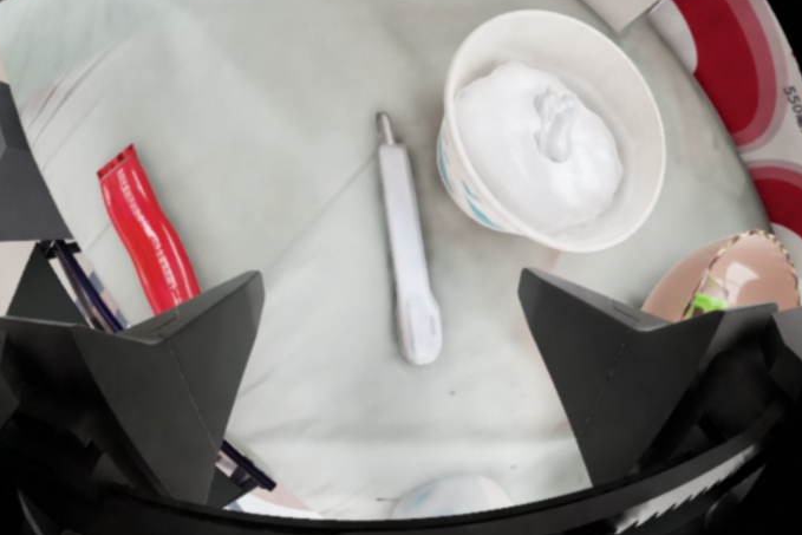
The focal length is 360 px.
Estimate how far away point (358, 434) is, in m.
0.216
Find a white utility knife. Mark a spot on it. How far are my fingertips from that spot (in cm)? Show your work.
Where the fingertips would meet: at (394, 285), depth: about 11.3 cm
White utility knife: at (398, 181), depth: about 19.4 cm
Ahead = object depth - fingertip depth = 19.4 - 11.3 = 8.1 cm
Right of the fingertips: about 0.6 cm
Down from the fingertips: about -5.4 cm
Straight-line distance = sqrt(ahead^2 + right^2 + down^2) = sqrt(8.1^2 + 0.6^2 + (-5.4)^2) = 9.8 cm
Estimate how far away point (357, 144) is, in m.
0.201
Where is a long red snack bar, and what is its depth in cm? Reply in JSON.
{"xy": [121, 180], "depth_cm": 18.2}
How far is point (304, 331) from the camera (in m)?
0.210
